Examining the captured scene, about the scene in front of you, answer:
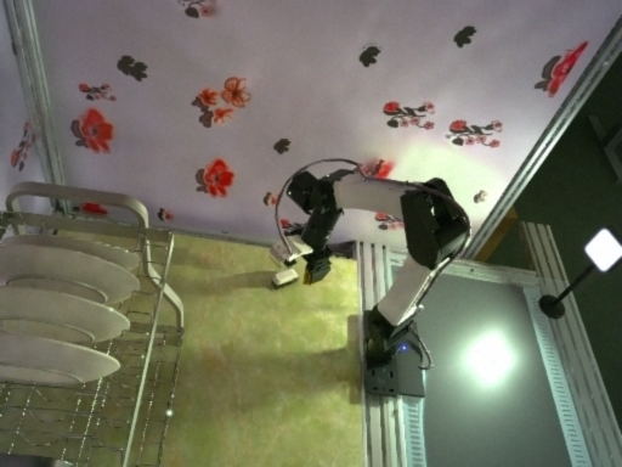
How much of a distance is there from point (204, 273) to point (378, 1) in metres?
0.679

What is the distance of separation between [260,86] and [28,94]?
446mm

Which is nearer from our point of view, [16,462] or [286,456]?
[16,462]

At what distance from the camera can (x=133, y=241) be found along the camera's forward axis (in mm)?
1258

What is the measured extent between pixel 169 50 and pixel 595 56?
2.637 ft

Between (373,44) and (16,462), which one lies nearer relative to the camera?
(16,462)

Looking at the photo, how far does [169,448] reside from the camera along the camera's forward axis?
3.233 ft

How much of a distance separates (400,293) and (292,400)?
31.1 centimetres

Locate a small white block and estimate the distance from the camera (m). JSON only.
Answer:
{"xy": [282, 280], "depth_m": 1.228}

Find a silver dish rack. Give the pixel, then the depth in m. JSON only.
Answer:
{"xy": [38, 190], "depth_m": 0.784}

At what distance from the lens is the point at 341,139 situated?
116.4cm

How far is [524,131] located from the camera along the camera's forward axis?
1.132 meters

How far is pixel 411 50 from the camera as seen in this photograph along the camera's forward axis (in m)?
1.004

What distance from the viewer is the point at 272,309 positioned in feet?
3.994

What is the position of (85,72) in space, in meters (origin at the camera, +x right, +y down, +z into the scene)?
(-0.435, -0.311, 1.051)

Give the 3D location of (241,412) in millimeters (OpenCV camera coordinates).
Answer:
(-135, 347, 1054)

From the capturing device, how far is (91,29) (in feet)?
3.228

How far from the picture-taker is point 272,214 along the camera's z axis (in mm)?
1343

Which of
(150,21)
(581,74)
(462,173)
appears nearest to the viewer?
(150,21)

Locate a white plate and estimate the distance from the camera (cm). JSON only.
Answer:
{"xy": [84, 364], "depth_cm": 60.2}
